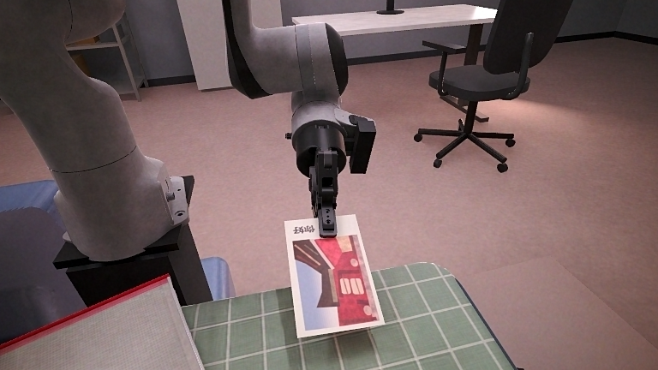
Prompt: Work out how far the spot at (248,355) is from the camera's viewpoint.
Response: ~38.3 centimeters

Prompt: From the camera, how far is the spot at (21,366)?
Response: ~38.0 centimeters

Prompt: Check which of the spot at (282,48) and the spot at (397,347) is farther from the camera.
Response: the spot at (282,48)

